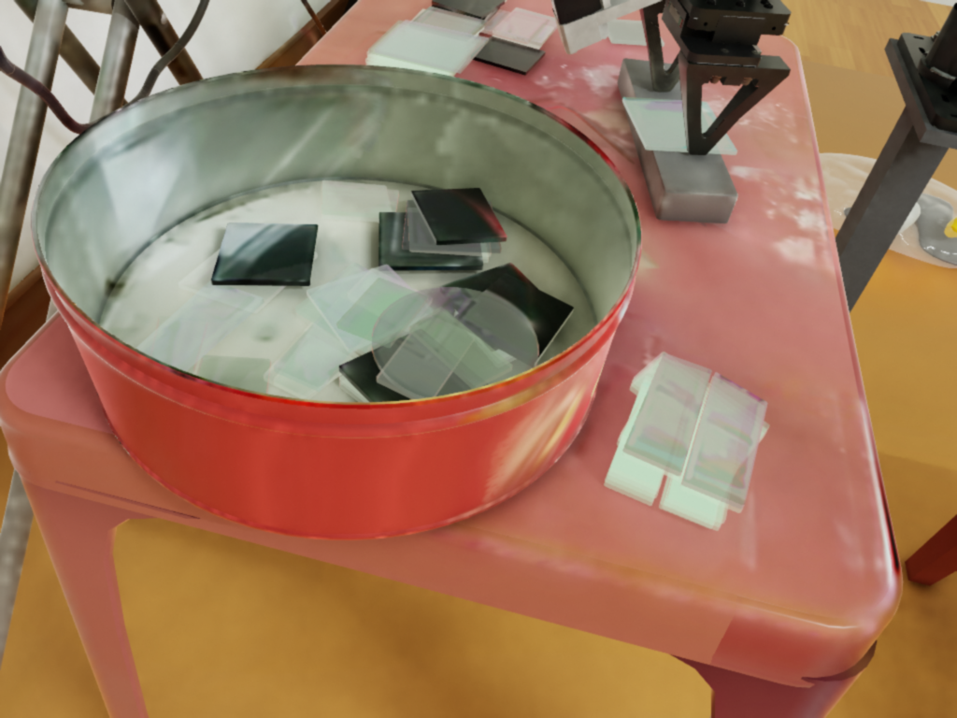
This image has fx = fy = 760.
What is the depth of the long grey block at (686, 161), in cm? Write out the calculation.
Actual size ~ 5.0 cm
Opposite edges: (643, 174), (712, 154)
Apparent size = sqrt((712 - 643)**2 + (174 - 154)**2) = 72 px
Depth = focal length * actual size / apparent size = 760 * 5.0 / 72 = 52.8 cm
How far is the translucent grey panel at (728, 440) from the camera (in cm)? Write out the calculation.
Actual size ~ 2.7 cm
Opposite edges: (697, 431), (756, 449)
Apparent size = sqrt((756 - 697)**2 + (449 - 431)**2) = 62 px
Depth = focal length * actual size / apparent size = 760 * 2.7 / 62 = 33.1 cm
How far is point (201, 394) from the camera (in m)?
0.265
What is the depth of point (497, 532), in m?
0.333
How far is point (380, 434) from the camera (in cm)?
26.8
